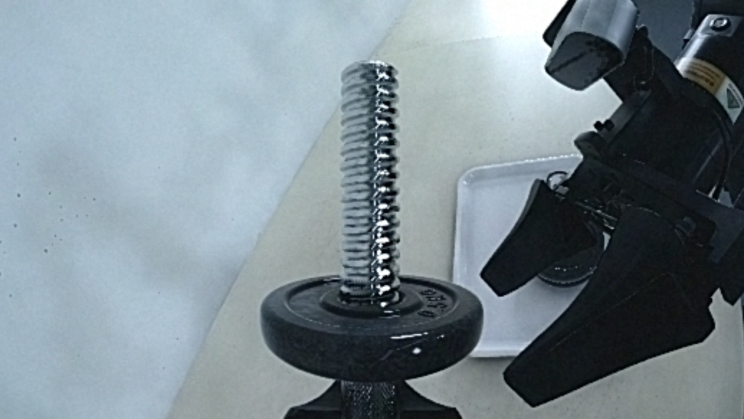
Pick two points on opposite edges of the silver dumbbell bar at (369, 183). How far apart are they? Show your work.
Real span ≈ 9.6 cm
Edge pixels: (369, 60), (369, 308)
Span in the image = 308 − 60 = 248 px
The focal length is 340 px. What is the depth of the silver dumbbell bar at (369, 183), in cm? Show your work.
Distance from the camera = focal length × real span / span in the image = 340 × 9.6 / 248 = 13.2 cm
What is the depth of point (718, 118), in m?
0.090
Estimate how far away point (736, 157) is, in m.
0.258
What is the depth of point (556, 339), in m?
0.090
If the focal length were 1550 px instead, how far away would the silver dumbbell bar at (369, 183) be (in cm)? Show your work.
Distance from the camera = focal length × real span / span in the image = 1550 × 9.6 / 248 = 60.0 cm
